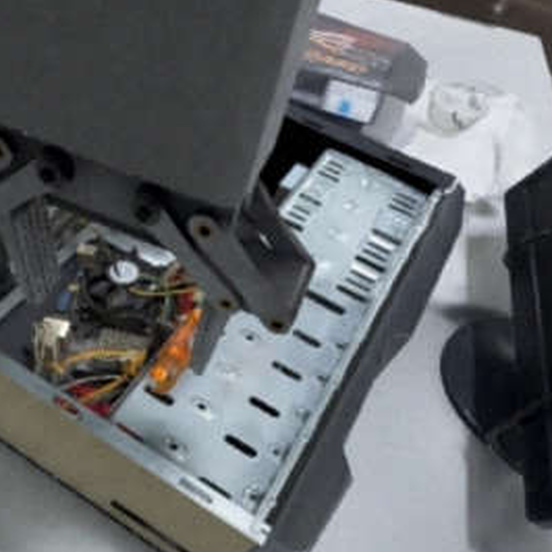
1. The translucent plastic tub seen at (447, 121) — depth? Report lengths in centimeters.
Roughly 89.6 centimetres from the viewpoint.
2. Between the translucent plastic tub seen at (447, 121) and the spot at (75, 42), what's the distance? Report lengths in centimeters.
Roughly 84.4 centimetres in a straight line.
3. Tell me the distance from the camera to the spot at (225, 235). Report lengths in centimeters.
15.3 centimetres, roughly.
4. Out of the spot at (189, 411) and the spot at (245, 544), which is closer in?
It's the spot at (245, 544).
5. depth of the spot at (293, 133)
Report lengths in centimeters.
I'd estimate 57.9 centimetres.
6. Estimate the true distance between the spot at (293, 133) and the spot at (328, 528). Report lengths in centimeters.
About 42.0 centimetres apart.
